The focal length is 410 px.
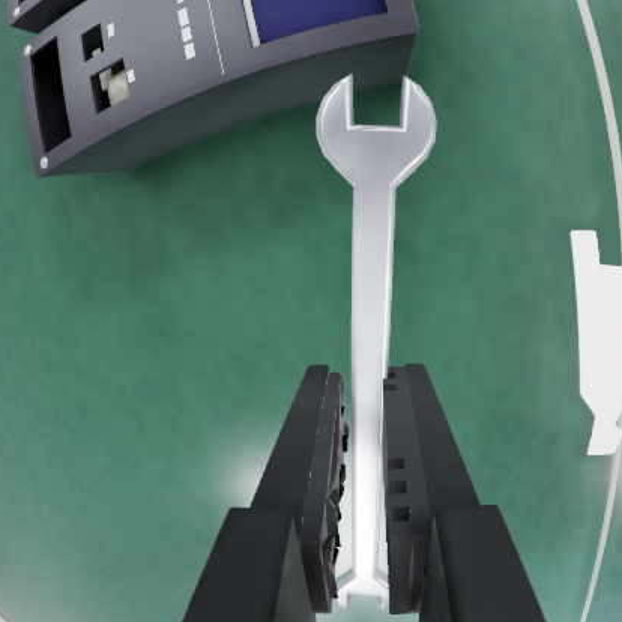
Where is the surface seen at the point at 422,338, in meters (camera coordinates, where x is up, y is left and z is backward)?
(-0.009, -0.037, -0.131)

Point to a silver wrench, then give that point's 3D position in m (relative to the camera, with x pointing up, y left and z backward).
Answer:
(368, 153), at (0.022, -0.007, -0.054)

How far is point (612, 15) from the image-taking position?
85 mm

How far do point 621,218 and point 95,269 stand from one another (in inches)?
7.35

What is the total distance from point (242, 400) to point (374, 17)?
128mm

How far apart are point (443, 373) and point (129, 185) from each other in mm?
127

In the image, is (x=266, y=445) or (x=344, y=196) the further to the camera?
(x=266, y=445)

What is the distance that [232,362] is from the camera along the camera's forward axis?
145 millimetres

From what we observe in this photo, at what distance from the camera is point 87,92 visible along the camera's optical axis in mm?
80

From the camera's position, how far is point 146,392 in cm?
15.6

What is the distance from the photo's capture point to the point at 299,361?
5.54 inches

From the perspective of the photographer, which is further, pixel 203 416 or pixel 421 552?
pixel 203 416

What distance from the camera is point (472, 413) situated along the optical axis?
13.7cm

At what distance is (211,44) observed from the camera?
2.88 inches

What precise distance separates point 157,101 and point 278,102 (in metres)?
0.037

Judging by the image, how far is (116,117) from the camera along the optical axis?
81 millimetres

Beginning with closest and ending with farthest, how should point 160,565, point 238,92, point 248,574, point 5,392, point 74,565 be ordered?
point 248,574, point 238,92, point 5,392, point 160,565, point 74,565

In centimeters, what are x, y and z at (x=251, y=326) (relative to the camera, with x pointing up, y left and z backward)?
(-0.5, 2.0, -14.0)

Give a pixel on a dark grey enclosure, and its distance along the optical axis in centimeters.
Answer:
(209, 48), 7.4 centimeters
